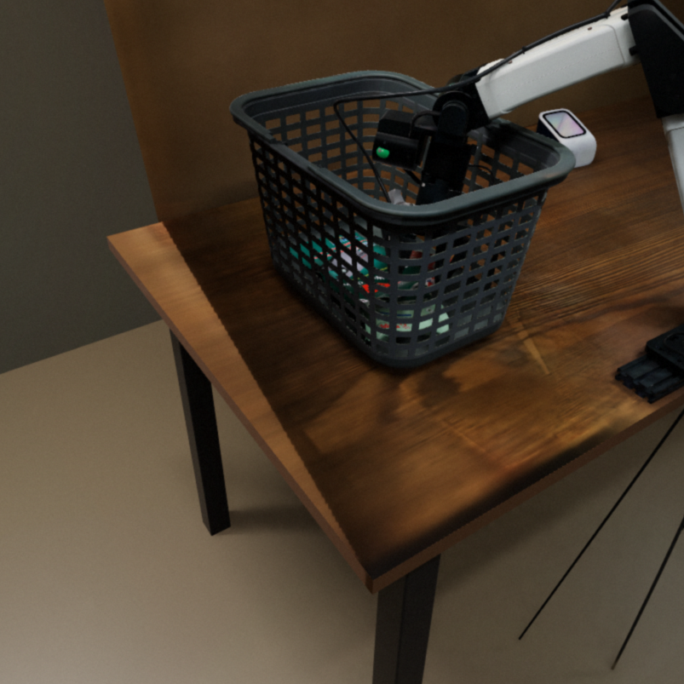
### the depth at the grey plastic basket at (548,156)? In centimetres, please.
87.2 centimeters

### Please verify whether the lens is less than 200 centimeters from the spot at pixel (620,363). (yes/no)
yes

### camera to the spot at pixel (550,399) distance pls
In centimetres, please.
91.0 centimeters

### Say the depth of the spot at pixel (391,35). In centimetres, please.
133.1 centimeters

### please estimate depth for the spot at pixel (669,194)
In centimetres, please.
138.3 centimeters

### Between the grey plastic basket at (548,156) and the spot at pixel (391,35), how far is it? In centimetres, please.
60.4 centimeters

